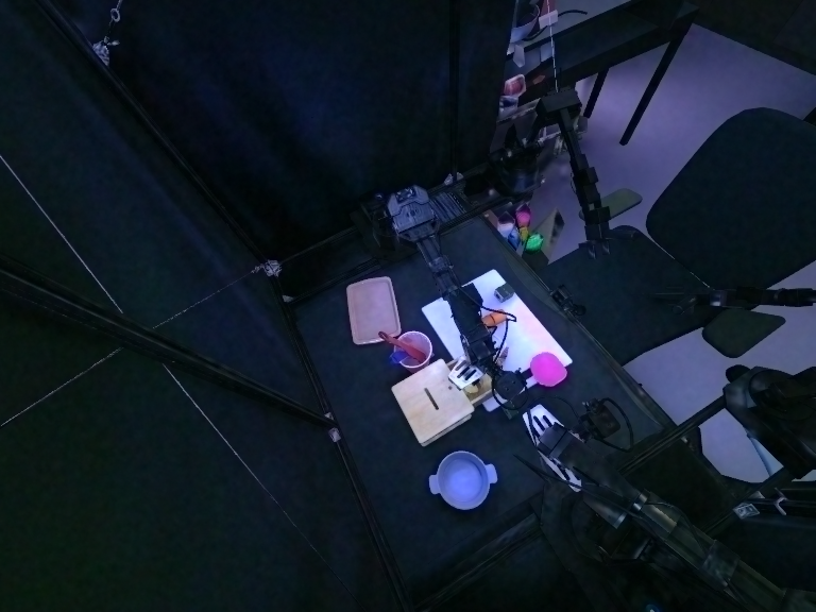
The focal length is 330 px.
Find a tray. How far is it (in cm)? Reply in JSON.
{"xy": [376, 309], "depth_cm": 105.5}
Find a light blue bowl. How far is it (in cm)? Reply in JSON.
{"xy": [464, 481], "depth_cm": 81.1}
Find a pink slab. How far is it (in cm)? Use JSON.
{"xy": [547, 373], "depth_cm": 90.0}
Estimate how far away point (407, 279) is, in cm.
110.0
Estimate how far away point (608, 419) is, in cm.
58.3
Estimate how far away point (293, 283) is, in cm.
114.5
